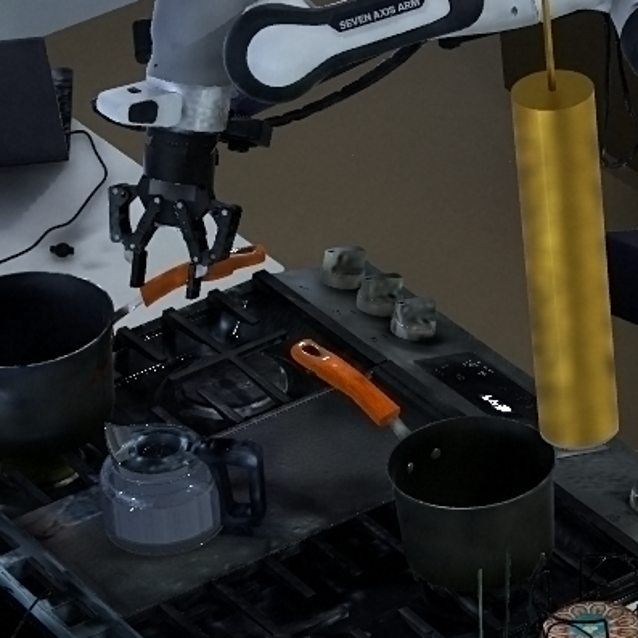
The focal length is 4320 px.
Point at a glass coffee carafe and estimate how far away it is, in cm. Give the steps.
Position in the image: (174, 466)
Endpoints: (99, 487), (264, 492)
Apparent size = sqrt((264 - 99)^2 + (492 - 487)^2) = 165 px
True size: about 16.8 cm
Distance = focal length * true size / apparent size = 4320 * 16.8 / 165 = 439.9 cm
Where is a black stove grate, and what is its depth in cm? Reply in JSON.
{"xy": [225, 593], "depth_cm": 432.8}
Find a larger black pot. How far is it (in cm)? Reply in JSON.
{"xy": [50, 330], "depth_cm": 466.7}
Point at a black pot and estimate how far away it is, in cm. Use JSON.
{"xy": [503, 494], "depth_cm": 439.2}
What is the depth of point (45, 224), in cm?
504.5
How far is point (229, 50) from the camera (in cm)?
429.8
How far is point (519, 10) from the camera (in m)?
4.343
